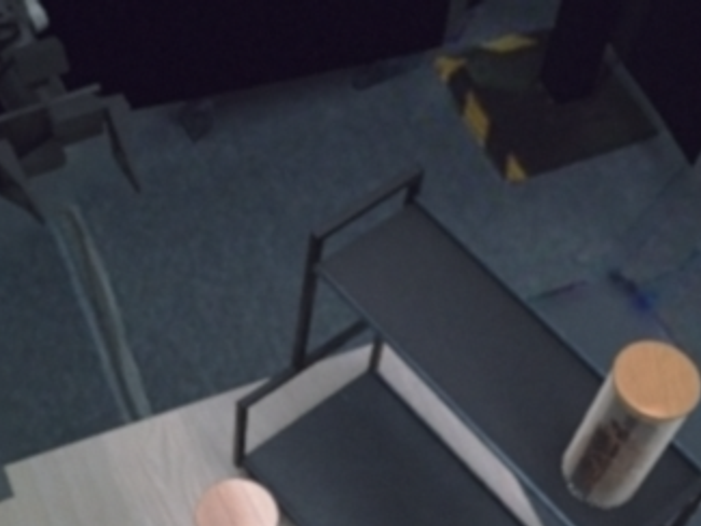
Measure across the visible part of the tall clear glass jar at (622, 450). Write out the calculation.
Actual size ≈ 6.2 cm
Edges: (582, 426), (649, 467)
Size in pixels = sqrt((649 - 582)^2 + (467 - 426)^2) = 79 px
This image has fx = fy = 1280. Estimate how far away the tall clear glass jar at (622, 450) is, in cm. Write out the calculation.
Distance = focal length * actual size / size in pixels = 1280 * 6.2 / 79 = 100.5 cm
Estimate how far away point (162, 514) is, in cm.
137.5
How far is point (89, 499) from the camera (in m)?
1.375
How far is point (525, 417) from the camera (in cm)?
111.2
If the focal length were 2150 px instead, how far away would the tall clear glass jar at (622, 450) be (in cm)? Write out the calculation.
Distance = focal length * actual size / size in pixels = 2150 * 6.2 / 79 = 168.7 cm
